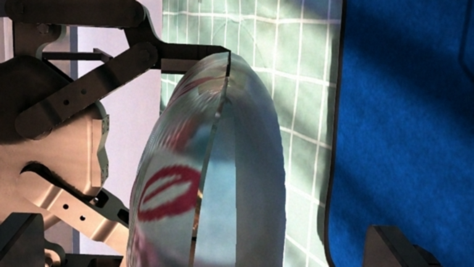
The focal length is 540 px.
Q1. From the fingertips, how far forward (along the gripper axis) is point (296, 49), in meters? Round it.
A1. 0.32 meters

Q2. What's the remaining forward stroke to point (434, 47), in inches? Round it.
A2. 7 inches

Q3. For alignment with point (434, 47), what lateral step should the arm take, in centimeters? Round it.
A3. right: 13 centimeters

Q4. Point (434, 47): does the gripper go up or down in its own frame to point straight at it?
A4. up

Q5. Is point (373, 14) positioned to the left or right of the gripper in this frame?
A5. right

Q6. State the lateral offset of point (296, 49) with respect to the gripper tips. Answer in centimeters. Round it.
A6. right: 7 centimeters

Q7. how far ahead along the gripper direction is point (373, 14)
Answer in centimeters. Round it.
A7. 22 centimeters

